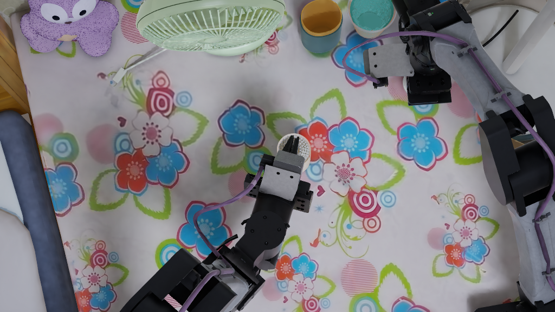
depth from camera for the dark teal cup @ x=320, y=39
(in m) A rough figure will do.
1.7
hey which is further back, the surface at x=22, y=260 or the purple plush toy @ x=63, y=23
surface at x=22, y=260
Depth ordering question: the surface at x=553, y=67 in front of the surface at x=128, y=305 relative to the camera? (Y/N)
N.
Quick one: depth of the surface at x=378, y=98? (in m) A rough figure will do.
1.8
